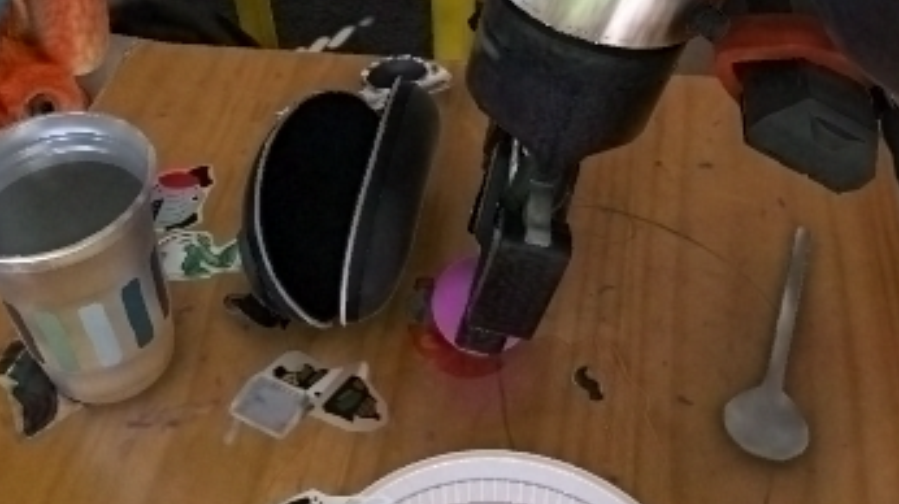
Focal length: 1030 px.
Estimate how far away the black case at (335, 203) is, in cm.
54.7
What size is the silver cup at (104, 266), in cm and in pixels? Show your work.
Real size ≈ 13.6 cm
Opposite edges: (0, 130), (171, 353)
Size in the image = √((171 − 0)² + (353 − 130)²) = 281 px
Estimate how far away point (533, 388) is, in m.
0.50
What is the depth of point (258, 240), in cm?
51.4
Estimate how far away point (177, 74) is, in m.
0.71
